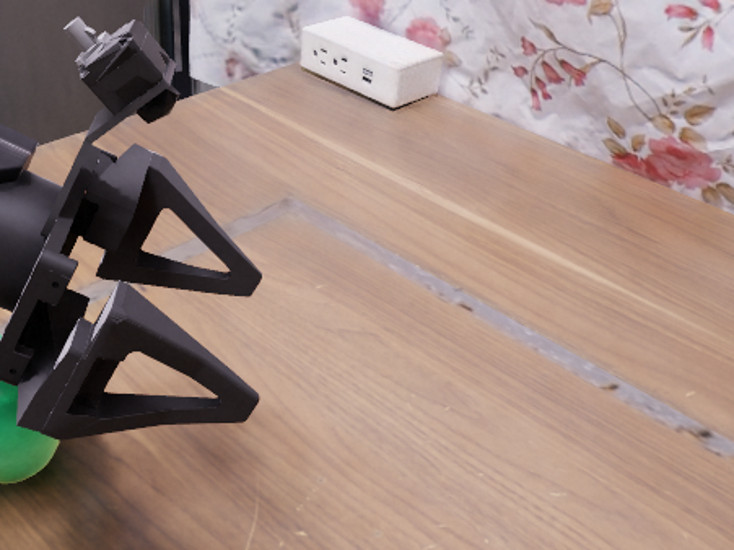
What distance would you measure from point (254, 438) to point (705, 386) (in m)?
0.291

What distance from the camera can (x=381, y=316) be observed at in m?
0.607

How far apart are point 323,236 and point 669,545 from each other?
334mm

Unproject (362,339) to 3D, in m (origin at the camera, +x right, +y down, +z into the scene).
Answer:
(-0.004, 0.043, 0.585)

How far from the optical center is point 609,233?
0.719m

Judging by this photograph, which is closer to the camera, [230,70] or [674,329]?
[674,329]

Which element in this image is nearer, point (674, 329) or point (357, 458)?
point (357, 458)

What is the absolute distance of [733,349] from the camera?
0.609 m

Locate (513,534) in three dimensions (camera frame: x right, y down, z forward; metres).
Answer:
(0.076, 0.136, 0.466)

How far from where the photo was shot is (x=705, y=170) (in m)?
0.752

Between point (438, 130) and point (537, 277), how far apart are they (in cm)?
24.4

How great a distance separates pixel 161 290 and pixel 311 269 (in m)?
0.111

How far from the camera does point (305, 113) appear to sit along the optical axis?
0.861 metres

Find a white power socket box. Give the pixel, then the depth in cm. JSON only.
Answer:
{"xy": [407, 82], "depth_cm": 87.0}

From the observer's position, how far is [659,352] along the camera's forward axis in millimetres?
600

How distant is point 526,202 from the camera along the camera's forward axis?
75.0cm

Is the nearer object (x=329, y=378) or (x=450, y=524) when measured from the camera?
(x=450, y=524)

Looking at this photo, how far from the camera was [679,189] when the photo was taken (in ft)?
2.576
